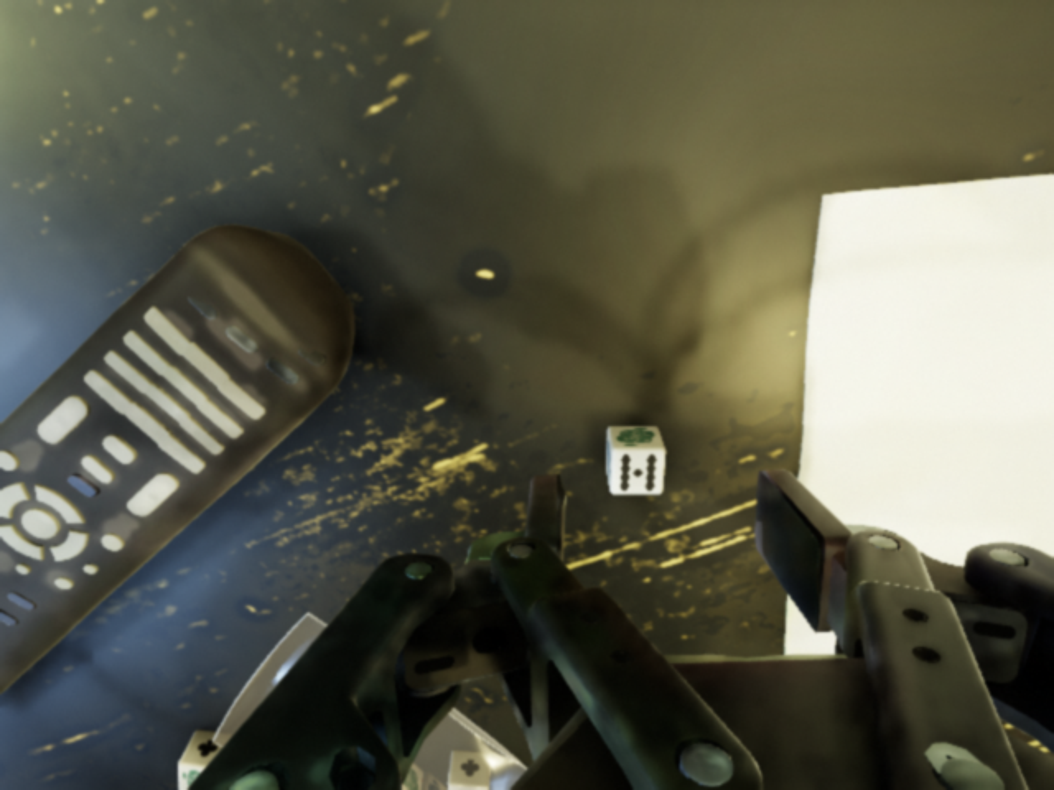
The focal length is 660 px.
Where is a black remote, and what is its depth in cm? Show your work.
Pixel: (173, 395)
Edges: (56, 368), (197, 516)
Size in pixels = sqrt((197 - 56)^2 + (516 - 368)^2) = 204 px
True size: about 5.4 cm
Depth = focal length * true size / size in pixels = 660 * 5.4 / 204 = 17.5 cm
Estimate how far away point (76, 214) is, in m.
0.18
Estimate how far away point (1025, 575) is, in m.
0.11
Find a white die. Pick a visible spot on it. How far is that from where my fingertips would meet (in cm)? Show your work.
Where the fingertips would meet: at (656, 502), depth: about 16.9 cm
White die: at (629, 455), depth: about 19.3 cm
Forward = object depth - fingertip depth = 19.3 - 16.9 = 2.4 cm
Right of the fingertips: about -0.3 cm
Down from the fingertips: about -1.0 cm
Total distance = sqrt(forward^2 + right^2 + down^2) = sqrt(2.4^2 + (-0.3)^2 + (-1.0)^2) = 2.6 cm
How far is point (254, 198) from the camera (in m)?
0.18
